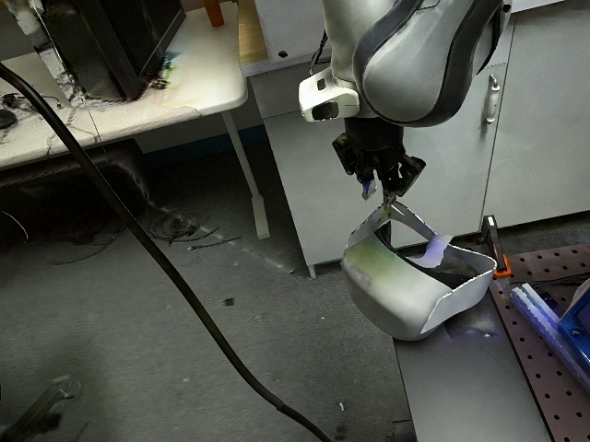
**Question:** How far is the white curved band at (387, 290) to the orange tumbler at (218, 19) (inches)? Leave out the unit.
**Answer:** 53.3

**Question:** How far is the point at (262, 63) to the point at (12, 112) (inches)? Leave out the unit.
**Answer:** 37.3

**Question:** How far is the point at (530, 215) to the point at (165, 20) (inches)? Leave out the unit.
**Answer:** 56.1

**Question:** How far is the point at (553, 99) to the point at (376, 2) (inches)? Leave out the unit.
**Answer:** 37.0

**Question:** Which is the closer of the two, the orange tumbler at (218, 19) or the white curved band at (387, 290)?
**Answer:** white curved band

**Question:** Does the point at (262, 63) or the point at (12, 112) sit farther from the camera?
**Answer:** point at (12, 112)

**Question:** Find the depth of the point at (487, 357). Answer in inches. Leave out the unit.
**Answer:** 23.2

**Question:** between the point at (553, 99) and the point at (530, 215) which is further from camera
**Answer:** point at (530, 215)

